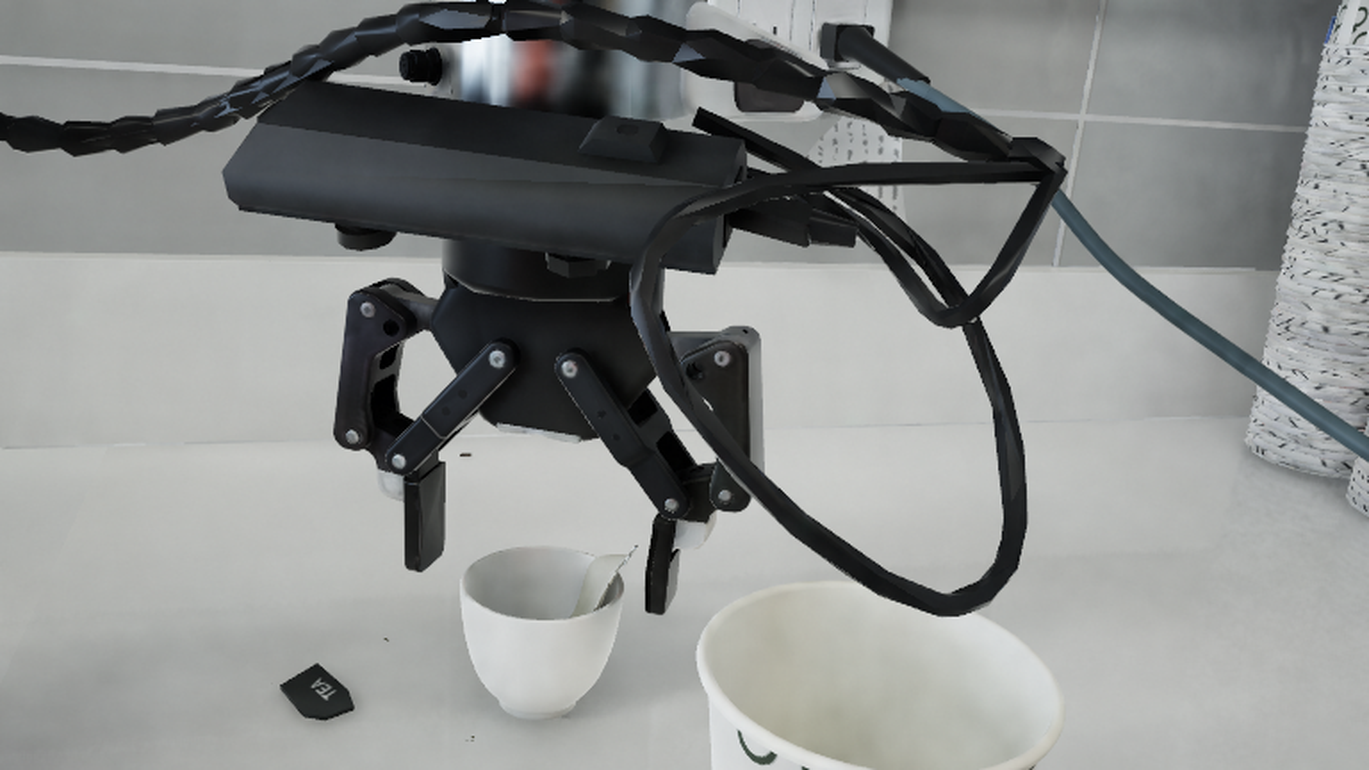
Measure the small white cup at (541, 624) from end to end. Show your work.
Physical span: about 6.8 cm
Endpoints: (541, 545), (541, 719)
Apparent span = 719 - 545 = 174 px
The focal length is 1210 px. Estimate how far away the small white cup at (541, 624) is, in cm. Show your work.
Distance from the camera = focal length * physical span / apparent span = 1210 * 6.8 / 174 = 47.3 cm
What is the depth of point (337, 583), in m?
0.545
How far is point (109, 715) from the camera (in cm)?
44.0
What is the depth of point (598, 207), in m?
0.293
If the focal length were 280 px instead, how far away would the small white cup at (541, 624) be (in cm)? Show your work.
Distance from the camera = focal length * physical span / apparent span = 280 * 6.8 / 174 = 10.9 cm
